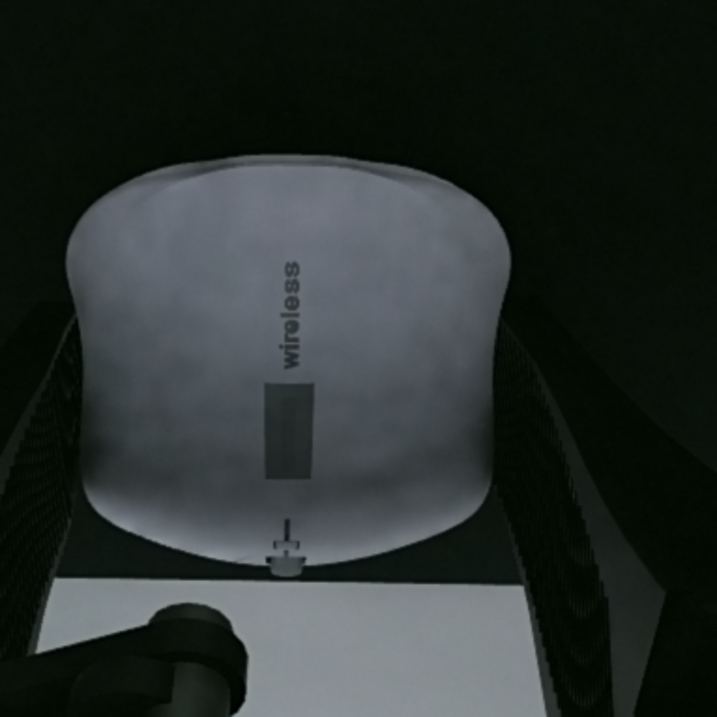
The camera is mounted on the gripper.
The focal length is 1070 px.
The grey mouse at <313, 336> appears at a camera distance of 121 mm.
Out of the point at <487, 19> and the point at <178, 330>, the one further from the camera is the point at <487, 19>.
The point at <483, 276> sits 131 mm from the camera.
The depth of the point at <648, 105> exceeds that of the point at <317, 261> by 39 mm.
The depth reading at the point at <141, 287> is 121 mm.
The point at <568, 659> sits 127 mm from the camera.
